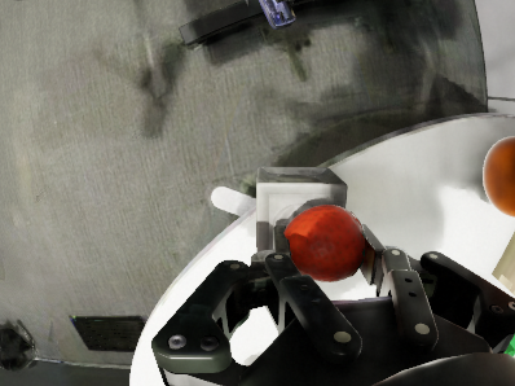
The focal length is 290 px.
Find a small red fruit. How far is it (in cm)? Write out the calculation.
Pixel: (317, 237)
Endpoints: (315, 205), (339, 280)
Size in pixels = √((339 − 315)² + (280 − 205)²) = 79 px
True size ≈ 4.2 cm
Distance = focal length × true size ÷ size in pixels = 290 × 4.2 ÷ 79 = 15.4 cm
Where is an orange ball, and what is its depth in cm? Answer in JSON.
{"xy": [504, 176], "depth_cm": 17.5}
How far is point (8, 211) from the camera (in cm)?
98.3
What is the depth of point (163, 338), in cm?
7.9
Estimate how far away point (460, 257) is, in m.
0.255
